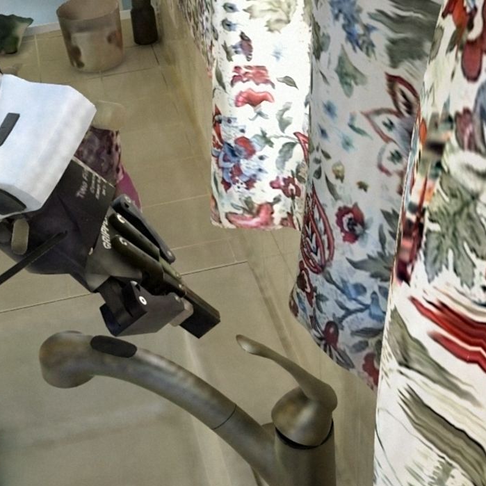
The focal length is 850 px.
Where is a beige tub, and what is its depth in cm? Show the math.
Pixel: (100, 33)
Endpoints: (63, 37), (121, 31)
Apparent size = √((121 - 63)² + (37 - 31)²) = 58 px
Real size ≈ 10.8 cm
Distance = focal length · real size / apparent size = 850 · 10.8 / 58 = 158.3 cm
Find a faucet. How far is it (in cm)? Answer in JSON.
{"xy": [73, 366], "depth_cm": 72.6}
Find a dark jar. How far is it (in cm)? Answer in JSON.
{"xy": [141, 8], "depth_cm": 162.8}
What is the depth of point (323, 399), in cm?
66.7
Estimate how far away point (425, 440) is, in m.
0.293
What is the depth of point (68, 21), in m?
1.531
